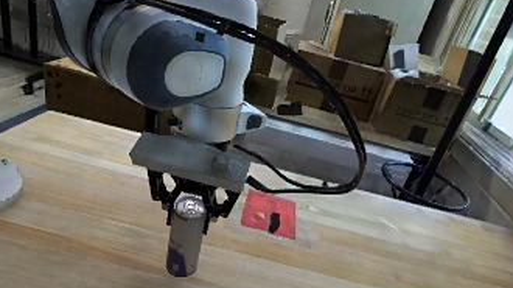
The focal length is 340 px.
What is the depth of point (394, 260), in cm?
76.8
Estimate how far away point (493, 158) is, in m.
1.30
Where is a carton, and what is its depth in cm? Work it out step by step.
Pixel: (376, 36)
Endpoints: (332, 29), (390, 43)
Apparent size = √((390 − 332)² + (43 − 29)²) = 60 px
Actual size ≈ 28.5 cm
Distance from the camera = focal length × actual size / apparent size = 340 × 28.5 / 60 = 161.5 cm
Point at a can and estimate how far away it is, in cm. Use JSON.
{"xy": [182, 251], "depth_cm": 52.4}
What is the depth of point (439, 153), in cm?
119.2
